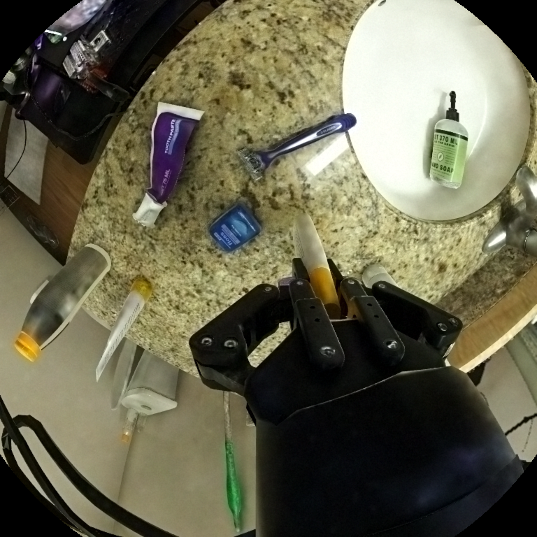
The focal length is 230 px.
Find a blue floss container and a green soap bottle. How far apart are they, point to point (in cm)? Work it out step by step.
Blue floss container: pixel (229, 225), depth ≈ 24.3 cm
Green soap bottle: pixel (447, 154), depth ≈ 26.8 cm
Gap in the image plane ≈ 38.3 cm
Depth gap = 26.8 − 24.3 = 2.5 cm
Straight-line distance = √(gap in the image plane² + depth gap²) = √(38.3² + 2.5²) = 38.4 cm
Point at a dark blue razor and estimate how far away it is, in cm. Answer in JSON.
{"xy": [347, 122], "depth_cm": 17.9}
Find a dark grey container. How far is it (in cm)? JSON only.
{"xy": [71, 294], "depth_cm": 20.4}
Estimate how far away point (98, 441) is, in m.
0.774
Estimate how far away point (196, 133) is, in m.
0.199
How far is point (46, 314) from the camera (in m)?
0.163
